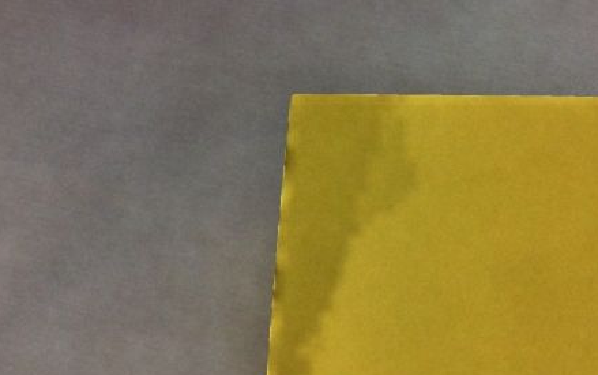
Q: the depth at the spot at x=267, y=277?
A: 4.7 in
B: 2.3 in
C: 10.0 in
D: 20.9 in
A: C
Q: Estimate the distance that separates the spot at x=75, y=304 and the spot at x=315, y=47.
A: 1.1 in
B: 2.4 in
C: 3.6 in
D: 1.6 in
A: C
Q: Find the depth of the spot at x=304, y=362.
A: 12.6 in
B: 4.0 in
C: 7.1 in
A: C
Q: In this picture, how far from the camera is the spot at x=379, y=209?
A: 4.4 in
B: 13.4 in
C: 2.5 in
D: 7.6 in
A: D
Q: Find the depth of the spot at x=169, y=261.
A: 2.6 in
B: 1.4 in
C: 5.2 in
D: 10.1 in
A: D
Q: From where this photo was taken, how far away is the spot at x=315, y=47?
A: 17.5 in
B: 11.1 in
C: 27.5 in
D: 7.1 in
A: B
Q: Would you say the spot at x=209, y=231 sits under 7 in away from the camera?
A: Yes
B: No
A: B
